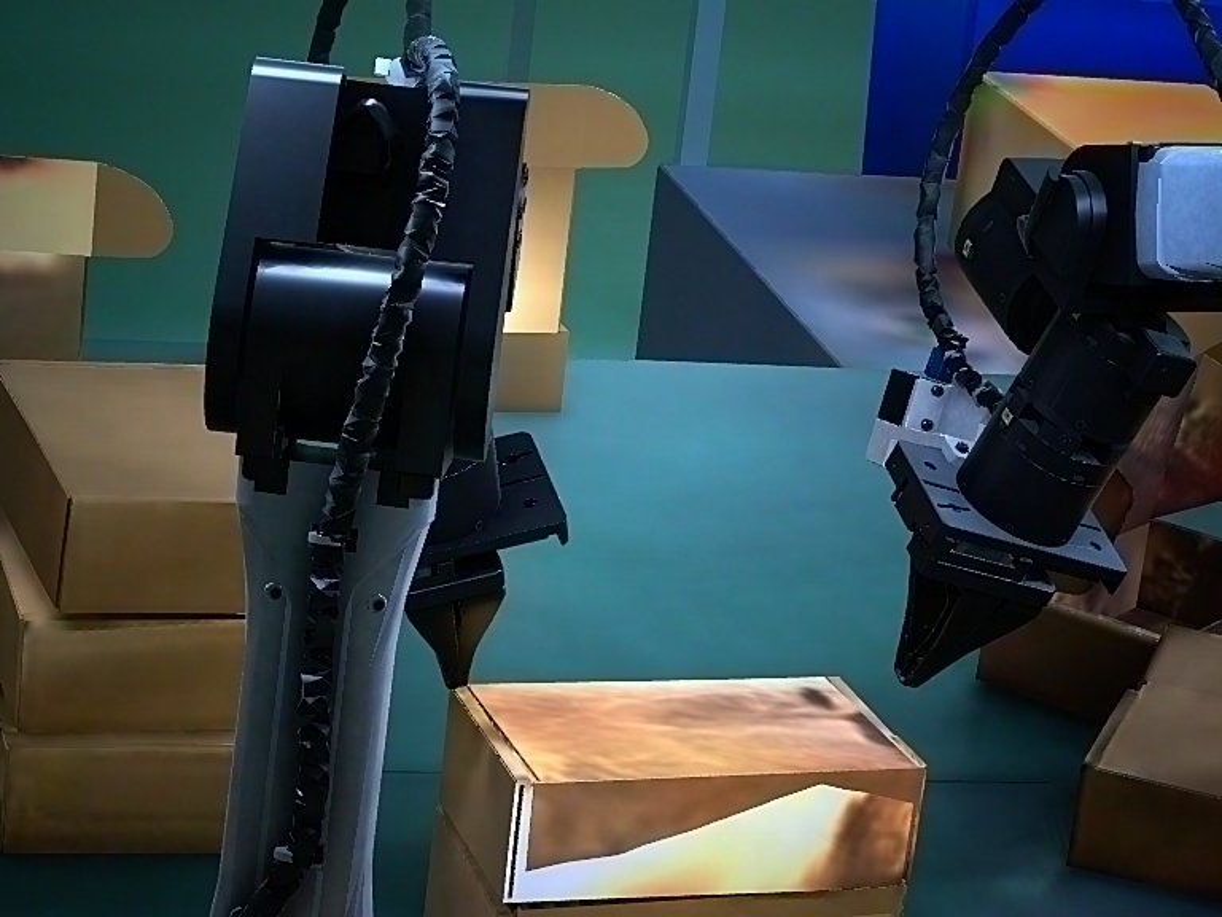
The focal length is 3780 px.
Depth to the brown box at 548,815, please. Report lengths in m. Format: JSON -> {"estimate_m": 1.59}
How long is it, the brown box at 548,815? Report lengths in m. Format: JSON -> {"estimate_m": 0.21}
